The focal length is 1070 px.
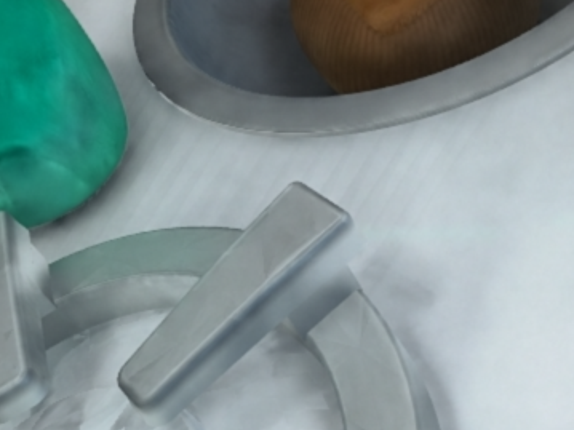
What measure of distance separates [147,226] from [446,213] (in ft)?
0.241

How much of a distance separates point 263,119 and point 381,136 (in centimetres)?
3.2

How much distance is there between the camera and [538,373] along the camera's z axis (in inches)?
7.01

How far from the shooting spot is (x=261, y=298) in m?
0.181

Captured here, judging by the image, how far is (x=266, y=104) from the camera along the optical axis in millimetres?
254

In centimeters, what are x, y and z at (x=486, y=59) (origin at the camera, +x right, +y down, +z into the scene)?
(4.4, -3.4, 23.1)

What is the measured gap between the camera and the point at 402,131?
0.231m

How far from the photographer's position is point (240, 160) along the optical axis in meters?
0.248

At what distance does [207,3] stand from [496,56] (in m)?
0.122

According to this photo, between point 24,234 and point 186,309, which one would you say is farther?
point 24,234

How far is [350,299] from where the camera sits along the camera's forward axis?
190mm

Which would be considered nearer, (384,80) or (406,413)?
(406,413)

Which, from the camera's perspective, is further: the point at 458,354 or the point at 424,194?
the point at 424,194

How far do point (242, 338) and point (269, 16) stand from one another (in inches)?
7.15

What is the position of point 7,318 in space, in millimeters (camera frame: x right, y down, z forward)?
(-53, 20, 205)

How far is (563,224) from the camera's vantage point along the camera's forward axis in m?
0.196

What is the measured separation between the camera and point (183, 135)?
0.867ft

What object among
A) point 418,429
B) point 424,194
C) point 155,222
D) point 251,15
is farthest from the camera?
point 251,15

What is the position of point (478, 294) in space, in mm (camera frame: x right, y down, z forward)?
(35, 15, 194)

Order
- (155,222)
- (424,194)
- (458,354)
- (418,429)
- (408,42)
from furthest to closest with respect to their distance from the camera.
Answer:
1. (408,42)
2. (155,222)
3. (424,194)
4. (458,354)
5. (418,429)

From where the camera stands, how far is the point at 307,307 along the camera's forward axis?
186 mm

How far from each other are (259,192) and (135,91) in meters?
0.065

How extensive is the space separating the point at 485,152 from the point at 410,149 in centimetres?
1.8
